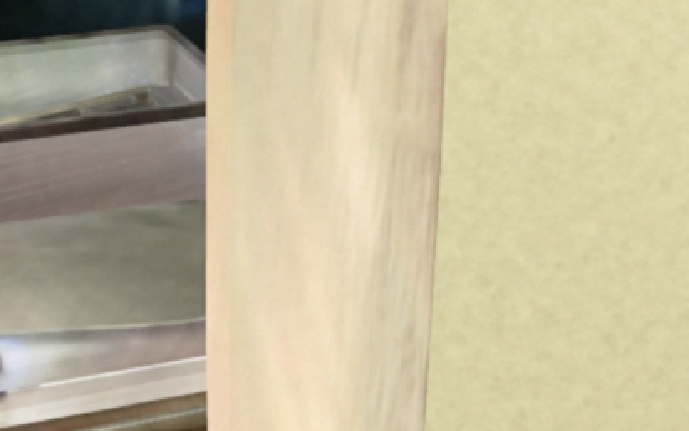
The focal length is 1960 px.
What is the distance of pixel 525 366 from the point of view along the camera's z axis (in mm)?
447

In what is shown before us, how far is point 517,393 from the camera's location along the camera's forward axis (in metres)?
0.45

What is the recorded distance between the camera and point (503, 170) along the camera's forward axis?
0.43 m

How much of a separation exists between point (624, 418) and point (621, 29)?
0.303ft

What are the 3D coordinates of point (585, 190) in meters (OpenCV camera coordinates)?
(0.052, -0.005, 0.429)

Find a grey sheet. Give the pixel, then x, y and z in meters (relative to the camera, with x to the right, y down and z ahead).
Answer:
(49, 274), at (-0.117, 0.023, 0.774)

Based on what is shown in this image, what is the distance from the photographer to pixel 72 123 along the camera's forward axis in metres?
0.82

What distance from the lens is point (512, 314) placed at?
0.44 metres

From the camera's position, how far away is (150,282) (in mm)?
776

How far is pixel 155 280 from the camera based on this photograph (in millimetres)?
777

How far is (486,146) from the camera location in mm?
427

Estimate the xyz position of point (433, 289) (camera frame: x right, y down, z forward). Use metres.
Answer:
(0.020, 0.016, 0.441)
